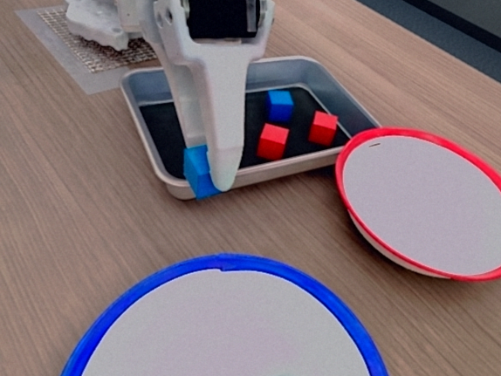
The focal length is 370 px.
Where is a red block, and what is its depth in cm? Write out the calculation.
Location: (322, 124)
Endpoints: (319, 143), (327, 114)
Apparent span = √((327 - 319)² + (143 - 114)²) = 30 px
True span ≈ 2.6 cm
Depth = focal length × true span / apparent span = 370 × 2.6 / 30 = 32.1 cm
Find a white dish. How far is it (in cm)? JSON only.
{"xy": [431, 229], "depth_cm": 28.0}
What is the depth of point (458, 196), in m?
0.302
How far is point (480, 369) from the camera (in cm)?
22.1
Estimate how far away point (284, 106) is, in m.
0.329
